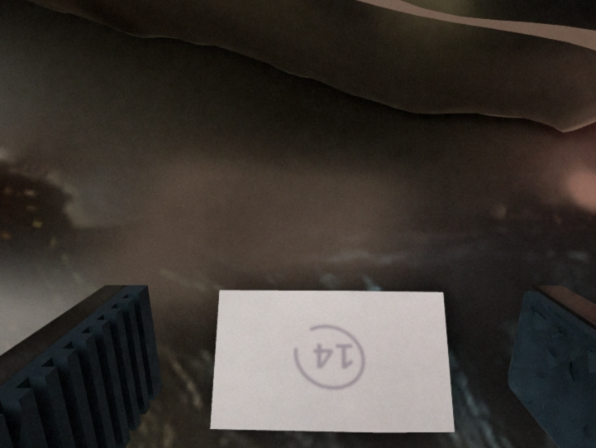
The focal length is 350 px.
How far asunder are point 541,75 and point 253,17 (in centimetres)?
6.1

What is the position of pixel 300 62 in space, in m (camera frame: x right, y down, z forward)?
(0.001, -0.042, 0.095)

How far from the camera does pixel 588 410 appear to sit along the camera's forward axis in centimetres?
4.9

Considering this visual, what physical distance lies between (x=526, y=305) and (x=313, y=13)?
0.224ft

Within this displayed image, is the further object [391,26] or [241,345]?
[241,345]

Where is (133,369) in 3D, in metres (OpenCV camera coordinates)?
(-0.031, 0.028, 0.065)

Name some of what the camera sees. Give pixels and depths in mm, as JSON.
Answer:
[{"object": "small white label", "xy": [298, 349], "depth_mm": 88}]

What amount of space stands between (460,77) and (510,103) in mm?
23

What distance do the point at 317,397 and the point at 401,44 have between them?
80mm

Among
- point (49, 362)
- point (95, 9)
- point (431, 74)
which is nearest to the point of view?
point (49, 362)

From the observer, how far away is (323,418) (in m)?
0.08

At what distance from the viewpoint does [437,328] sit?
0.09 m

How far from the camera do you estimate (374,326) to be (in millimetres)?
88

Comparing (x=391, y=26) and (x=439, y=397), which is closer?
(x=391, y=26)

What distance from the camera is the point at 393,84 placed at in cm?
8.5

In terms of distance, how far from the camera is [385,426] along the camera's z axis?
0.266 ft

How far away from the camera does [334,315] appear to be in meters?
0.09

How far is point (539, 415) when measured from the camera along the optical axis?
0.06 metres
